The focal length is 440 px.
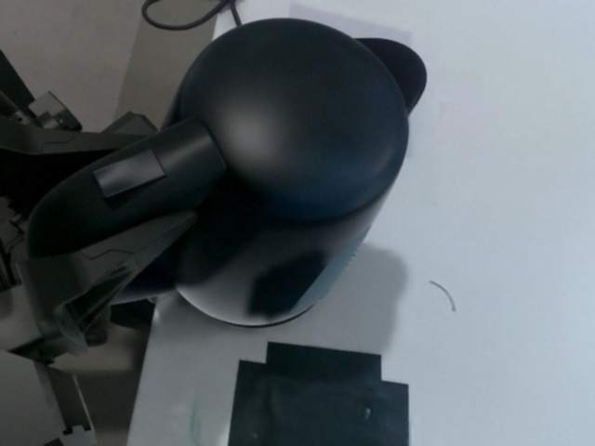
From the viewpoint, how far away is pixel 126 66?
1.318 meters

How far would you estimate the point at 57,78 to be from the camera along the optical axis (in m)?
1.271

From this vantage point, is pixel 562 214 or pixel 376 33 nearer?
pixel 562 214

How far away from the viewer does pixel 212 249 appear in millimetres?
227

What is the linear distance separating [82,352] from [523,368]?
15.35 inches

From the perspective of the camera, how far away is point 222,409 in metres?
0.367

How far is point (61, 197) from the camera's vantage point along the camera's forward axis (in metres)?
0.189

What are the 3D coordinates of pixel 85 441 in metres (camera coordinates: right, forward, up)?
(-0.080, 0.166, -0.082)

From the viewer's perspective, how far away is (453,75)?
1.706 feet

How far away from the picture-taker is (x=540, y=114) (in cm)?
52.1

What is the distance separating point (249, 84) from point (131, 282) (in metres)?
0.155

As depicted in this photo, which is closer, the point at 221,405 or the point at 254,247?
the point at 254,247

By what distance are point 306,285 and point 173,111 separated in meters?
0.123

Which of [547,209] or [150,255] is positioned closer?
[150,255]

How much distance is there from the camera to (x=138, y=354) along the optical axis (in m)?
1.067

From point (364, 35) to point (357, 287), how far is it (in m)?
0.300

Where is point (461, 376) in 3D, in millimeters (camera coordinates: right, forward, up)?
(151, 406, -141)
